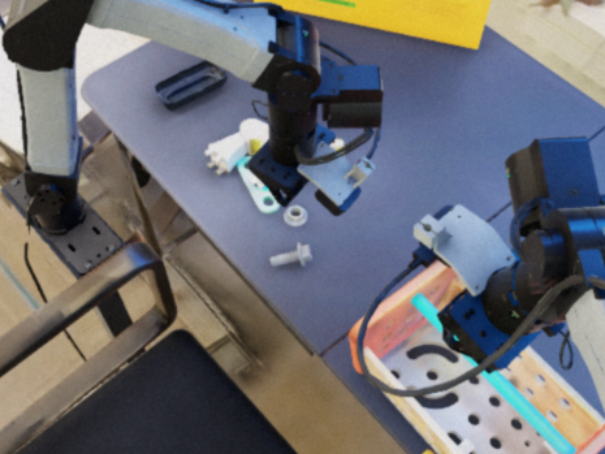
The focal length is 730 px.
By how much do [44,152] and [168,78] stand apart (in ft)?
1.074

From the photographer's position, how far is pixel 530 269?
1.594ft

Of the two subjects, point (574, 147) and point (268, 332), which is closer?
point (574, 147)

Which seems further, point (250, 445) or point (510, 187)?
point (250, 445)

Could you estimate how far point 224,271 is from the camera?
1.770 metres

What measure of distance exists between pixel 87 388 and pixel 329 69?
2.020 ft

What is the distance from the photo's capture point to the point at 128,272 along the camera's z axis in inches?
37.69

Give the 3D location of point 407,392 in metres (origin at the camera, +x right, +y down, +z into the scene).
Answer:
(0.076, 0.119, 0.530)

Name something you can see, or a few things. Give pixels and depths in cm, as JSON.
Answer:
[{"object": "black open container", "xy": [193, 82], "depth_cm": 115.6}, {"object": "grey plastic bolt", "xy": [285, 258], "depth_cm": 97.4}]

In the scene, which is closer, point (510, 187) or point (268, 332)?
point (510, 187)

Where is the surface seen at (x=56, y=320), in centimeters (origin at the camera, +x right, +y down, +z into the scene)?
(-31.1, 11.9, 91.7)

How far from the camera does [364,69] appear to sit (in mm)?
807

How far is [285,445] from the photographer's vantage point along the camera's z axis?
1.007 meters

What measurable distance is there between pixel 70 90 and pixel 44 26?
123 mm

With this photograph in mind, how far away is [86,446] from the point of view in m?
0.997

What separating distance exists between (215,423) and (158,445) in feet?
0.273

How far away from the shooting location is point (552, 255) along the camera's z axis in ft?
1.506

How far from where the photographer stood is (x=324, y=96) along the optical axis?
78.9 cm
